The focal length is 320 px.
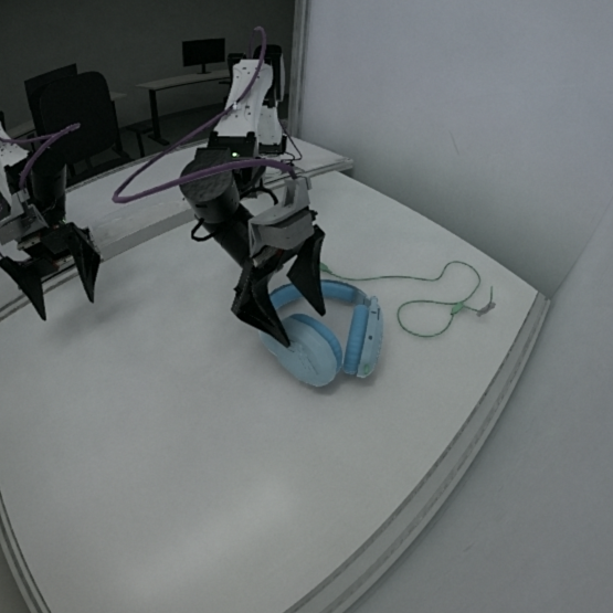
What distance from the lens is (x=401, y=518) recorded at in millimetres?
341

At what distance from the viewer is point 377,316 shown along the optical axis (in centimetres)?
43.8

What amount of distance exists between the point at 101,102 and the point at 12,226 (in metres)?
1.88

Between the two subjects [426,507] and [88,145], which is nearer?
[426,507]

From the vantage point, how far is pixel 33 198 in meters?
0.39

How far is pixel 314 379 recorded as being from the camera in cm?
41.8

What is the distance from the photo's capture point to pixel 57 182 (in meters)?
0.35

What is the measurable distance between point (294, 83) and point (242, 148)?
2.785 ft

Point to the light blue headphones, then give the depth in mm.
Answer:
[318,346], 396 mm

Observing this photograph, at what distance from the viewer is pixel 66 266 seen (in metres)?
0.55

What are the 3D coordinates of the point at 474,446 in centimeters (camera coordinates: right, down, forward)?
(25.5, 21.0, 41.3)

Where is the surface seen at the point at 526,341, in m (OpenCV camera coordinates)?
(0.457, 0.072, 0.564)

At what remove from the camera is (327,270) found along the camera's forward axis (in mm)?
622

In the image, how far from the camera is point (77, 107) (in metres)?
1.34

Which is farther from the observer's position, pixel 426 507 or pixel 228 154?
pixel 426 507

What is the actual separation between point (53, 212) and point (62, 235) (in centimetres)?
8.7

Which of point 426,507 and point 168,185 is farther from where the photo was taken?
point 426,507

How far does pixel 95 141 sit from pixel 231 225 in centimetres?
194.8
